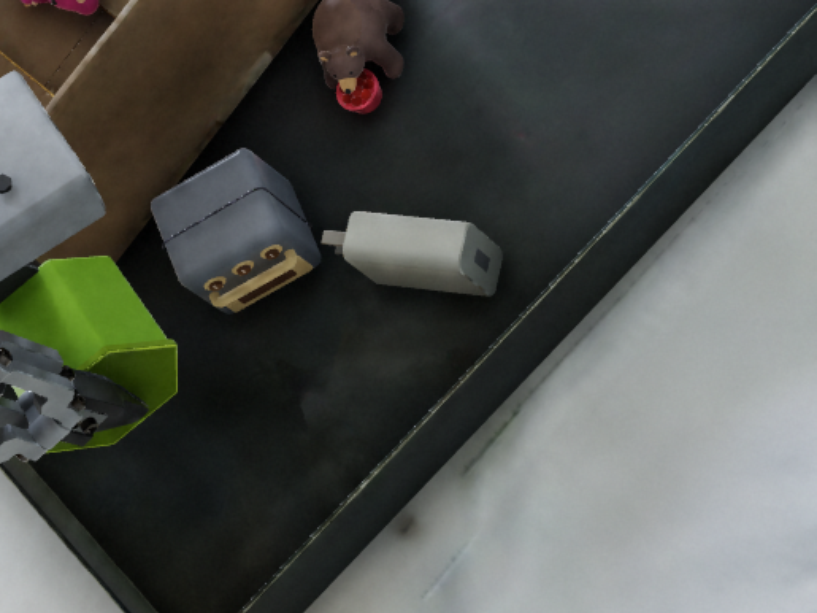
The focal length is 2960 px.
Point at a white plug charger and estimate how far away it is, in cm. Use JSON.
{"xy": [367, 250], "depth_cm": 102.4}
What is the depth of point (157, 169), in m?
1.085
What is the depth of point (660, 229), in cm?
101.6
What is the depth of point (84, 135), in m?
1.041
